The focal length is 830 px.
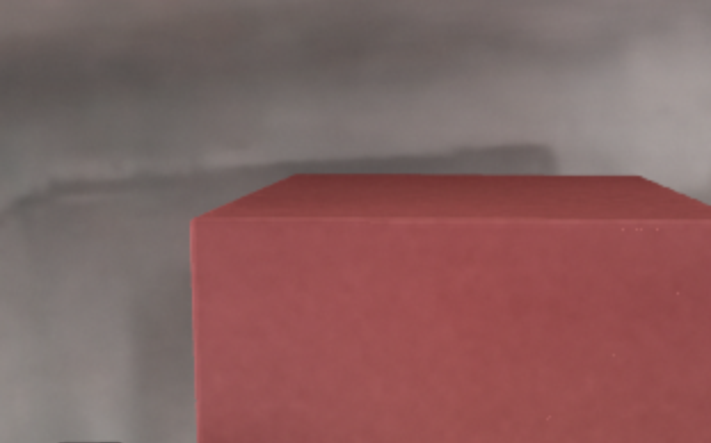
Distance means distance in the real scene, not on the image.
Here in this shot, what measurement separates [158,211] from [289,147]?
0.100 ft

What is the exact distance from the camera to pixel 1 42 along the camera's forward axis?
0.17m

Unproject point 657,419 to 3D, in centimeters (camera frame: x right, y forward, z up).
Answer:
(3.9, 10.5, -2.6)

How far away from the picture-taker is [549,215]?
0.349 feet

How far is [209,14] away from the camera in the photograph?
0.16 metres

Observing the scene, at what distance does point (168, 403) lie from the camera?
0.19 m

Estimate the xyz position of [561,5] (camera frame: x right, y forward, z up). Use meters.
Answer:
(0.041, 0.160, 0.043)

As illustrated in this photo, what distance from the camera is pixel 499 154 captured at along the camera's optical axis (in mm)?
169

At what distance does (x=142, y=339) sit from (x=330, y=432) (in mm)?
84

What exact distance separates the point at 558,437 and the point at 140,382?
0.349 ft

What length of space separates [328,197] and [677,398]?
0.06m

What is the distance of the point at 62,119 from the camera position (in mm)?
180

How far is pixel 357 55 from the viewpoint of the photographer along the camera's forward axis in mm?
169

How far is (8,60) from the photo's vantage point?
174 millimetres

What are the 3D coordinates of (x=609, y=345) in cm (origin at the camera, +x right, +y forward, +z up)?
(3.3, 10.5, -1.6)

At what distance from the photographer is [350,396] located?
0.360ft
